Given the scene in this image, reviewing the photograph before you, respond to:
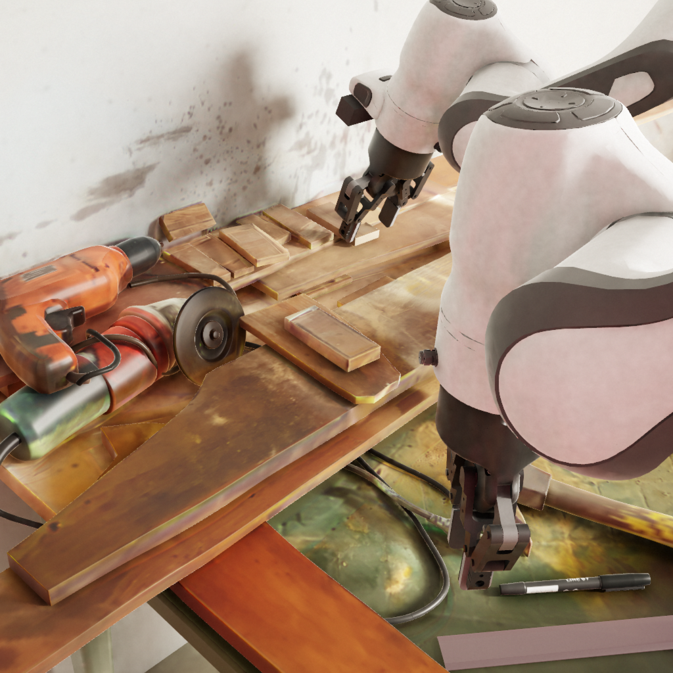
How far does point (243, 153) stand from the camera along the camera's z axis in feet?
4.167

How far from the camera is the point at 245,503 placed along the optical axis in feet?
3.029

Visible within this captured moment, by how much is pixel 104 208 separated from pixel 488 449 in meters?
0.675

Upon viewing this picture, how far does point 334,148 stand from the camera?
139.8 centimetres

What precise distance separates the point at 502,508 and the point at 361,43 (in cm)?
87.1

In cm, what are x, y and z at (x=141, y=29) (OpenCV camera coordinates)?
(-20.6, -32.5, 107.6)

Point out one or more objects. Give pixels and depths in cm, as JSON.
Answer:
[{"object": "purple ruler", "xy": [587, 634], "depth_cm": 89.1}, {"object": "orange drill", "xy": [28, 320], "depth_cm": 101.4}, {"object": "black power cable", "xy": [444, 573], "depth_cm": 93.5}]

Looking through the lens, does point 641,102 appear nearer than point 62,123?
Yes

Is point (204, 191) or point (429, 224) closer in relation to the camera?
point (204, 191)

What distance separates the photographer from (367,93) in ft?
3.888

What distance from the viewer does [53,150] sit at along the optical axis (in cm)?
106.3

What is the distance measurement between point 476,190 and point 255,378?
1.814 ft

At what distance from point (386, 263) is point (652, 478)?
18.03 inches

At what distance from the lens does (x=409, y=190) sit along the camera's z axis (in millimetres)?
1280

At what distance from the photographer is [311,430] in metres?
0.985

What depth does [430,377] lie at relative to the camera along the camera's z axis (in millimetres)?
1109

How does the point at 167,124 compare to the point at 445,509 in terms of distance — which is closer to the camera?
the point at 445,509

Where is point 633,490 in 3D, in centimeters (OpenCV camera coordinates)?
(30.6, 15.9, 104.8)
